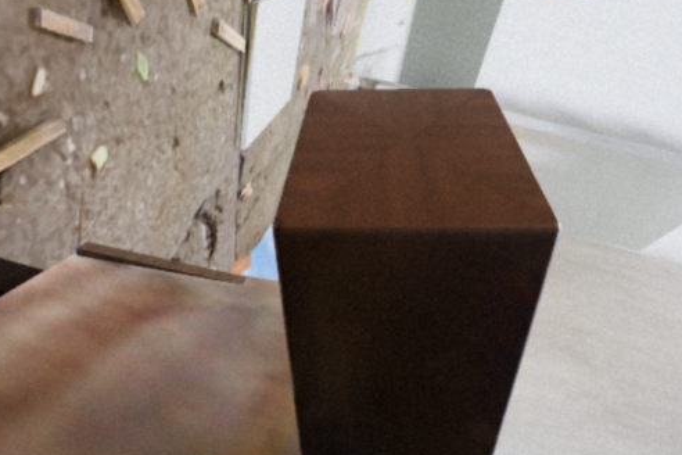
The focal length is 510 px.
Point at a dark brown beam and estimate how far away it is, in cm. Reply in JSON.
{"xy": [415, 201], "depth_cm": 7.3}
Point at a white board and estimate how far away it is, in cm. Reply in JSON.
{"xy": [284, 20], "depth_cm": 104.2}
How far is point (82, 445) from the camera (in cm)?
19.7
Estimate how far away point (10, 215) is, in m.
0.45
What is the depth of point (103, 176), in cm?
56.2
